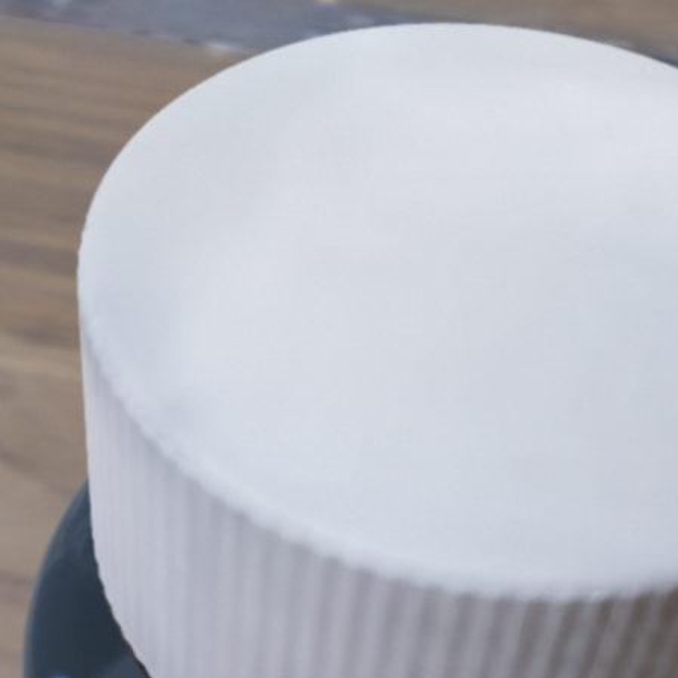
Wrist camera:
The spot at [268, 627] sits 61 millimeters from the camera.
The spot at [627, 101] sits 77 millimeters from the camera.
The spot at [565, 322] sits 65 millimeters from the camera.
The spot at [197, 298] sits 65 millimeters from the camera.
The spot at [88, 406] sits 68 millimeters from the camera.
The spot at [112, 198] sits 69 millimeters from the camera.
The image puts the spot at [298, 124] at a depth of 74 millimeters.
